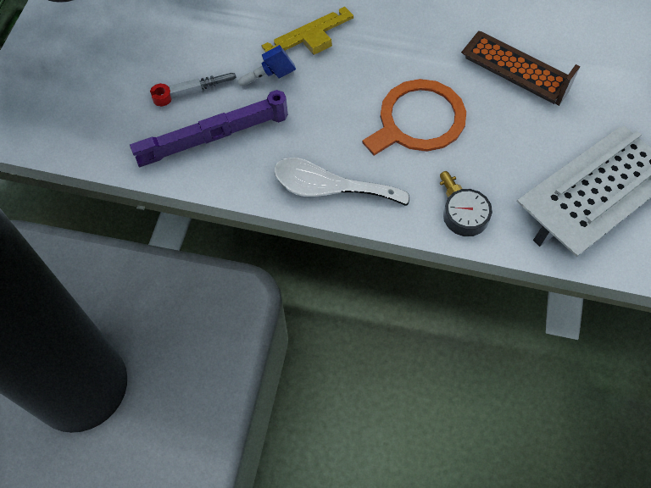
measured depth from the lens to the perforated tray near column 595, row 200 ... 70 centimetres
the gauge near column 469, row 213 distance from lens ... 71 centimetres
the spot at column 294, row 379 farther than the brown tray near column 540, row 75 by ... 49 centimetres
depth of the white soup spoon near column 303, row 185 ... 74 centimetres
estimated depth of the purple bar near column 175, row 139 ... 74 centimetres
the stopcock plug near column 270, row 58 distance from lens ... 77 centimetres
